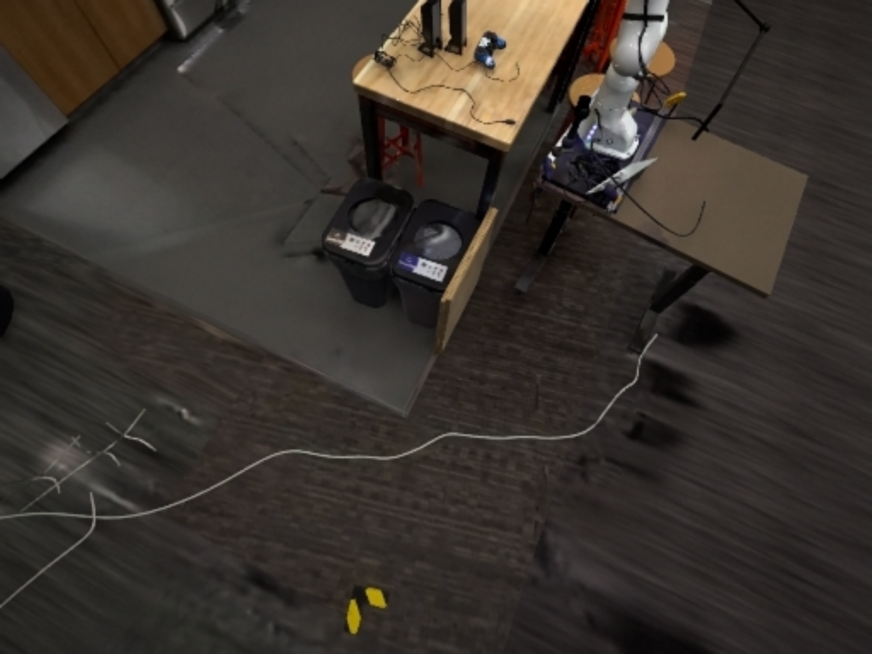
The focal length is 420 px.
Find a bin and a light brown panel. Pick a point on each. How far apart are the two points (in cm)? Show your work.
Bin: pixel (367, 286), depth ≈ 195.8 cm
Light brown panel: pixel (445, 309), depth ≈ 164.6 cm
Difference across the image ≈ 37.5 cm
Depth difference = 195.8 − 164.6 = 31.2 cm
Total distance = √(difference across the image² + depth difference²) = √(37.5² + 31.2²) = 48.8 cm
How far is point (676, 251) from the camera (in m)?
1.424
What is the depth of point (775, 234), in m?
1.464
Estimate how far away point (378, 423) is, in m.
1.966
